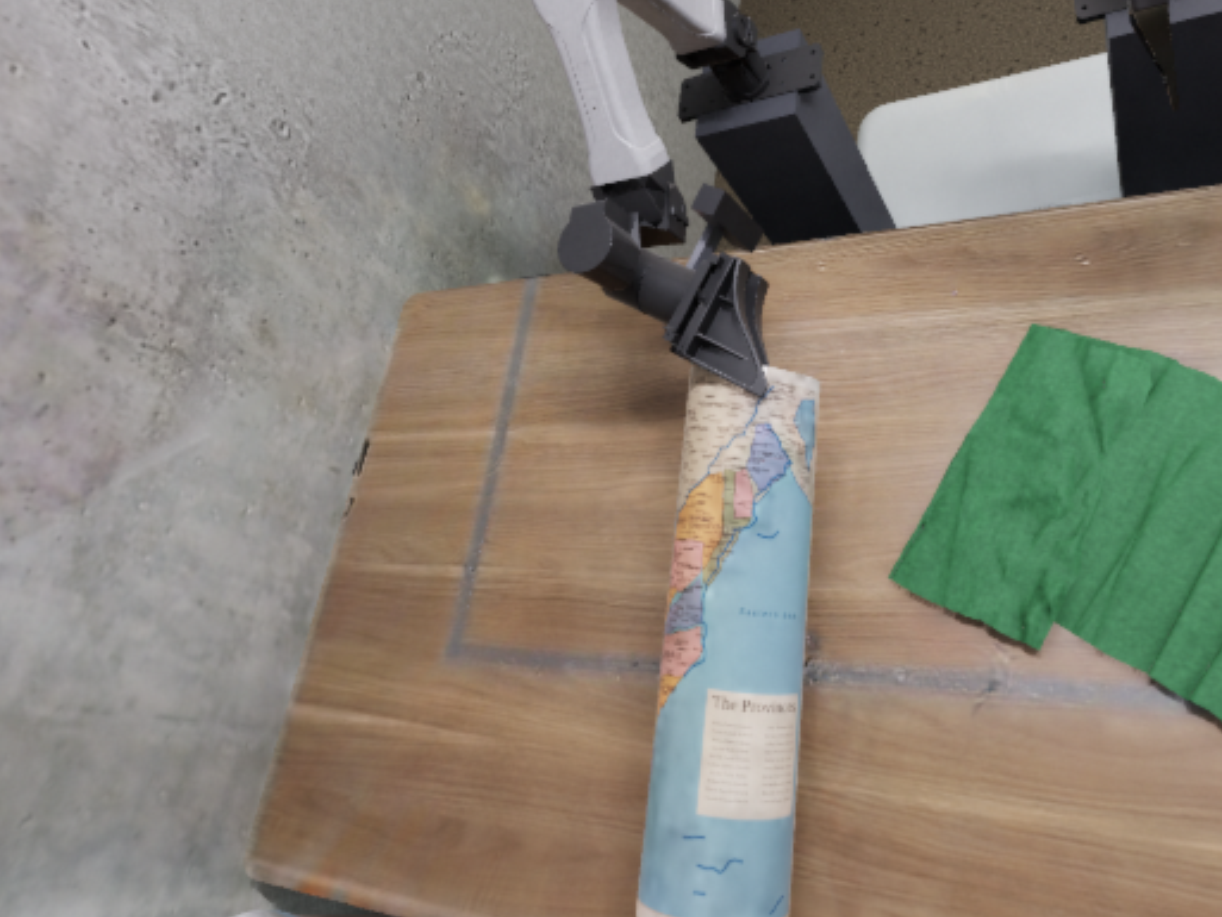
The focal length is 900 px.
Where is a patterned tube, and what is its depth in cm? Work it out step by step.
Location: (722, 818)
Endpoints: (662, 648), (804, 662)
Size in the image = sqrt((804 - 662)**2 + (662 - 648)**2) = 143 px
Actual size ~ 11.9 cm
Depth = focal length * actual size / size in the image = 900 * 11.9 / 143 = 74.9 cm
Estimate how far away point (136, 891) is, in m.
0.90
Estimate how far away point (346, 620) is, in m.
1.09
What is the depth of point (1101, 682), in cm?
72.4
